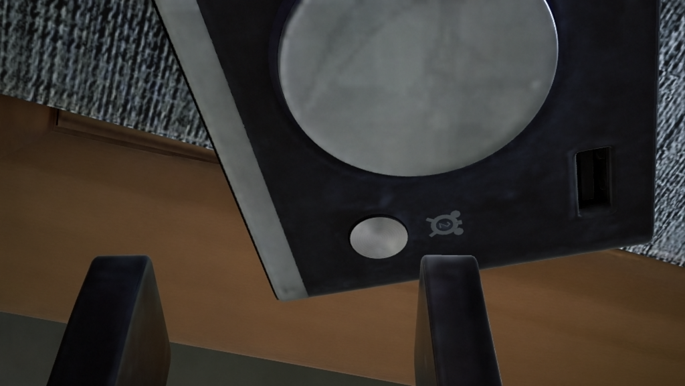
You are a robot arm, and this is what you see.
Need to know how much deeper point (610, 369) is than point (245, 124).
Answer: 14.2 centimeters
Need to know how much deeper point (591, 179) is than point (95, 264).
Answer: 3.2 centimeters
Need to know how much deeper point (397, 316) is than point (220, 28).
Answer: 13.6 centimeters
Find the real distance, not the image one, between point (610, 369) and point (397, 316).
Answer: 7.7 centimeters
20 centimeters: is point (306, 15) farther than that from the camera? Write 1 for yes and 0 for no.
Answer: 0
